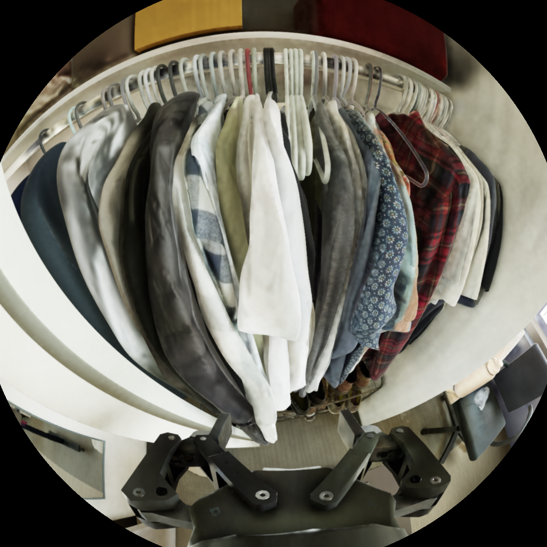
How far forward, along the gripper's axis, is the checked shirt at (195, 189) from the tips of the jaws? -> That'd be 0.011 m.
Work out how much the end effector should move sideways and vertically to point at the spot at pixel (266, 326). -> Move 0.018 m left and 0.068 m up to align with the spot at pixel (266, 326).
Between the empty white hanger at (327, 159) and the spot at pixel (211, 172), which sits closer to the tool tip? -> the spot at pixel (211, 172)
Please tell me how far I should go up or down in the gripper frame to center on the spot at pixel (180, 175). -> The up/down offset of the spot at pixel (180, 175) from the tool axis, in the tool frame, is 0.231 m up.
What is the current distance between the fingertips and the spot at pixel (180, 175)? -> 0.256 m from the fingertips.
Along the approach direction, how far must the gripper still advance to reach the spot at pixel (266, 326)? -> 0.096 m from the fingertips.
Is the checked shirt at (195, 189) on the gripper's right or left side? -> left
